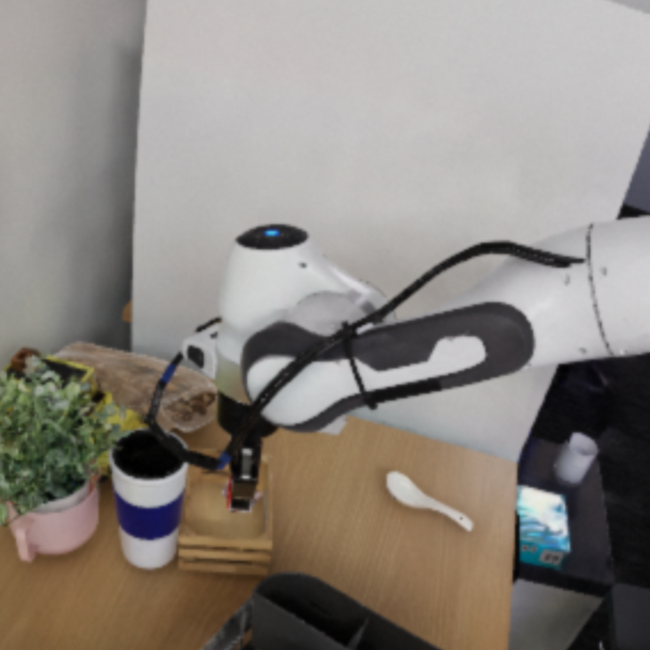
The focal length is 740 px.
Along the camera's viewing axis, the spot at (92, 65) is 1.086 metres out.
The potted plant at (33, 504) is at a depth of 0.760 metres.
The z-distance from the camera to the spot at (129, 632) is 0.748 metres.
Seen from the camera, of the spot at (181, 117) and the spot at (520, 273) the further one is the spot at (181, 117).
Comparing how far the spot at (566, 582) and the spot at (397, 10) are from the camera, the nearer is the spot at (397, 10).
Looking through the camera, the spot at (195, 186) is about 1.104 metres away.
